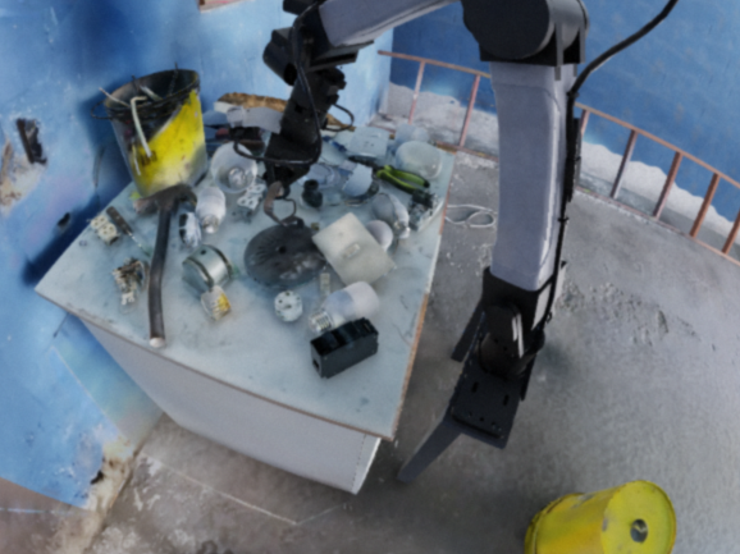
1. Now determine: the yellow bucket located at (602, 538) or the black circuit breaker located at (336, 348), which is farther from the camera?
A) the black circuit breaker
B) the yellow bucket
B
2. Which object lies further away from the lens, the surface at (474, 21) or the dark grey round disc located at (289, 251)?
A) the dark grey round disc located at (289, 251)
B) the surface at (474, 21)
A
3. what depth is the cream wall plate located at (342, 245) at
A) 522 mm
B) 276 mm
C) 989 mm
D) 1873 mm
A
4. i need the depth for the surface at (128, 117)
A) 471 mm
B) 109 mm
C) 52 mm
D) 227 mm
A
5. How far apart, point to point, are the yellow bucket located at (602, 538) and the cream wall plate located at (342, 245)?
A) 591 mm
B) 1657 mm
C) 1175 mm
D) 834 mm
D
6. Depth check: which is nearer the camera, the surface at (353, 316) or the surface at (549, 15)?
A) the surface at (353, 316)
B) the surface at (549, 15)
B
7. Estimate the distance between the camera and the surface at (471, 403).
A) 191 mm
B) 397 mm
B
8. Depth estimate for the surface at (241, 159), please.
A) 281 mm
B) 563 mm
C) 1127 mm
B
